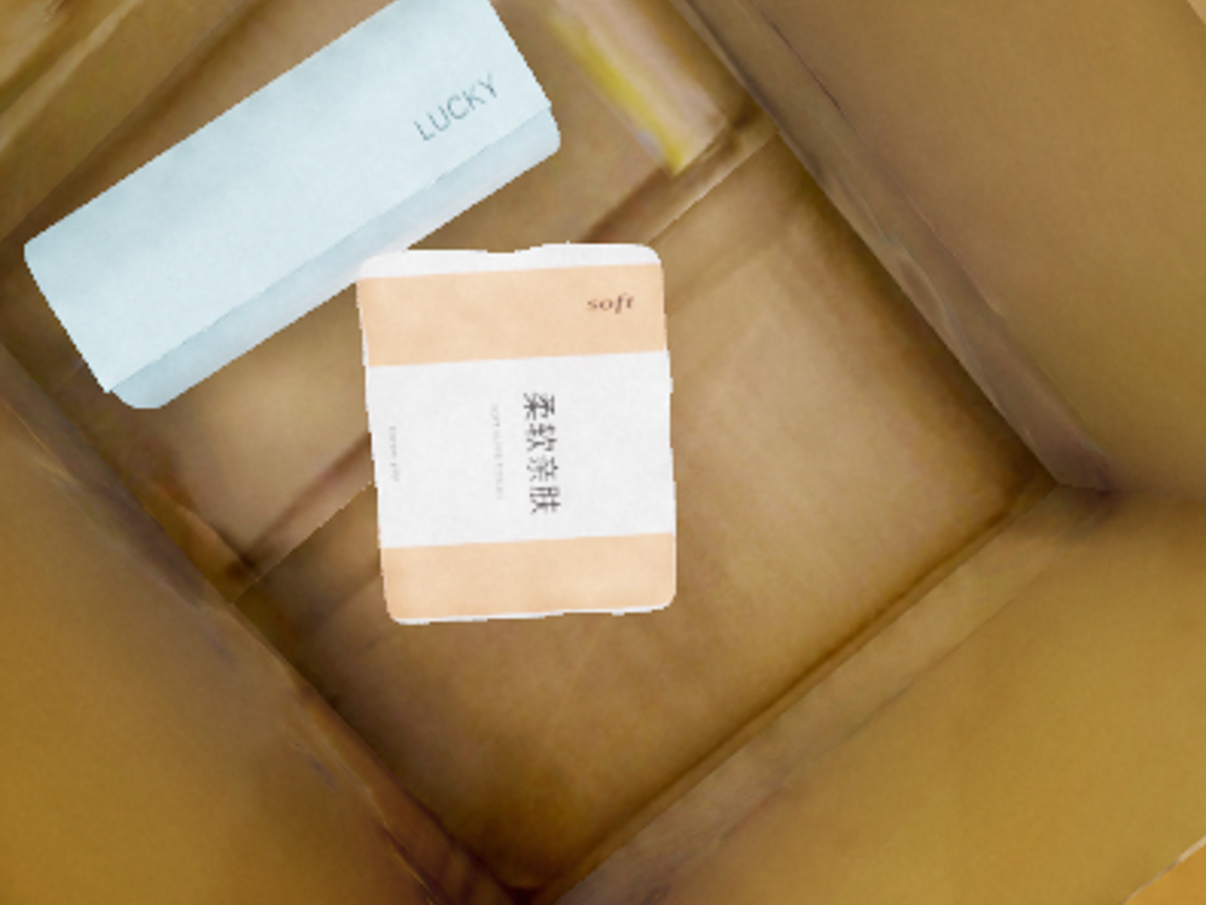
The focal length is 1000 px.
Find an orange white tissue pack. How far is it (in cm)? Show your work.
Pixel: (525, 354)
Endpoints: (509, 253), (528, 617)
Span in the image = √((528 − 509)² + (617 − 253)²) = 364 px
Physical span ≈ 10.5 cm
Depth = focal length × physical span / span in the image = 1000 × 10.5 / 364 = 28.8 cm
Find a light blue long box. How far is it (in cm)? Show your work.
Pixel: (126, 291)
Endpoints: (71, 337), (517, 49)
Span in the image = √((517 − 71)² + (337 − 49)²) = 531 px
Physical span ≈ 15.4 cm
Depth = focal length × physical span / span in the image = 1000 × 15.4 / 531 = 29.0 cm
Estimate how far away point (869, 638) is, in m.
0.342
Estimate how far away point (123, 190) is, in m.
0.294
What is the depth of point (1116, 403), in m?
0.259
